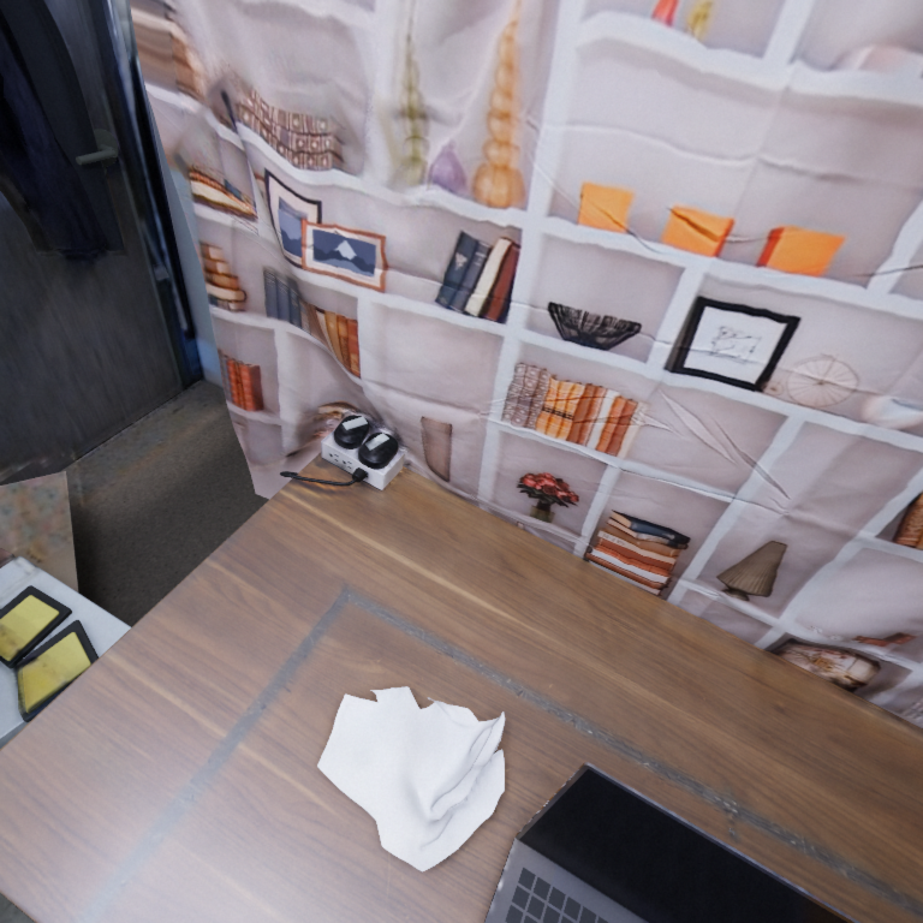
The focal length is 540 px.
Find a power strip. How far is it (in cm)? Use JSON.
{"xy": [377, 454], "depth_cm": 95.2}
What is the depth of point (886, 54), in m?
0.419
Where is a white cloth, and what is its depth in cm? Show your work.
Pixel: (424, 768)
Opposite edges: (328, 740), (496, 804)
Size in pixels = sqrt((496 - 328)**2 + (804 - 740)**2) = 180 px
True size ~ 22.4 cm
Distance = focal length * true size / size in pixels = 540 * 22.4 / 180 = 67.2 cm
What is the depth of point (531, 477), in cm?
86.5
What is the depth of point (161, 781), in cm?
63.2
